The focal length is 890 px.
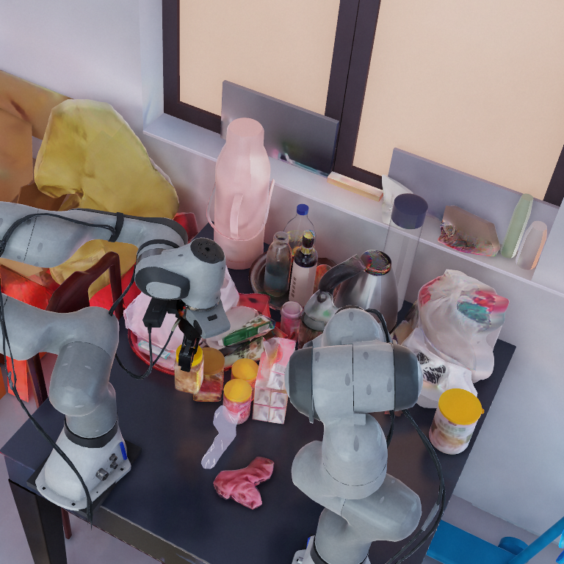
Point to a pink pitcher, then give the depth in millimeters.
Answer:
[236,230], 2371 millimeters

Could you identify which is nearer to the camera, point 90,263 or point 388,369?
point 388,369

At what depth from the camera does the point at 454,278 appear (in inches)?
87.22

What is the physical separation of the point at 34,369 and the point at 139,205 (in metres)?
0.58

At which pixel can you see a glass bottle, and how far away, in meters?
[282, 275], 2.407 meters

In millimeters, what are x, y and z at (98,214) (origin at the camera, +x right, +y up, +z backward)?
(-369, 137, -1791)

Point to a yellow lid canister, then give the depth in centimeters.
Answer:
(450, 443), 211.0 centimeters

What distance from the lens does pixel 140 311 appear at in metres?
2.27

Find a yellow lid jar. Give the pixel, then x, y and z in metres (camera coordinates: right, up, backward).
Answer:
[194,381], at (-0.196, -0.225, -2.006)

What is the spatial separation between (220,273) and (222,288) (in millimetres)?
538

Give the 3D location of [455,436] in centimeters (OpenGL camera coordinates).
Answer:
(40.8, -36.3, -208.9)

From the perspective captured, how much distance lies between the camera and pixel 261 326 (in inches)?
88.45

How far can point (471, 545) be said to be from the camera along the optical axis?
8.944 ft

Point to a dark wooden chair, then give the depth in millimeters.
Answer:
[76, 295], 2214 millimeters

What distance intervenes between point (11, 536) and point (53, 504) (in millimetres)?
585

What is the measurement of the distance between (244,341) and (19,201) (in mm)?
739

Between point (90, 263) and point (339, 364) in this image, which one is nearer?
point (339, 364)

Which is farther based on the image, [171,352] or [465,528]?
[465,528]

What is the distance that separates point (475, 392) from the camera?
7.248ft

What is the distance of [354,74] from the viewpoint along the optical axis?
2251mm

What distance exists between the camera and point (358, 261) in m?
2.24

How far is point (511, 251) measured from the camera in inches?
90.17
